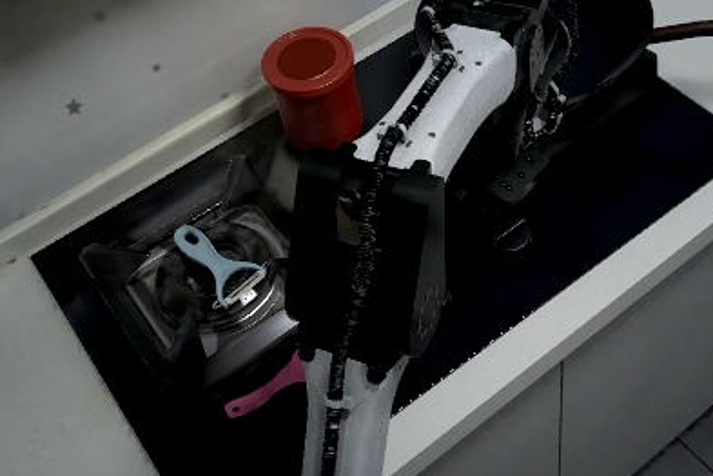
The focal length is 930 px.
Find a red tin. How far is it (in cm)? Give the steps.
Pixel: (309, 59)
Opposite edges: (274, 95), (355, 83)
Apparent size = √((355 − 274)² + (95 − 83)²) = 82 px
Physical size ≈ 9.6 cm
Distance = focal length × physical size / apparent size = 930 × 9.6 / 82 = 108.9 cm
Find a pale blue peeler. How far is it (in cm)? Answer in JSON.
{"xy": [222, 266], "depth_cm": 101.5}
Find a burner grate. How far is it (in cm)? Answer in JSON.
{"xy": [196, 375], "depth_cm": 95.1}
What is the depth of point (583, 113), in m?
1.123
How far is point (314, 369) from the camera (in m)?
0.623
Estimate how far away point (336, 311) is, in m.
0.599
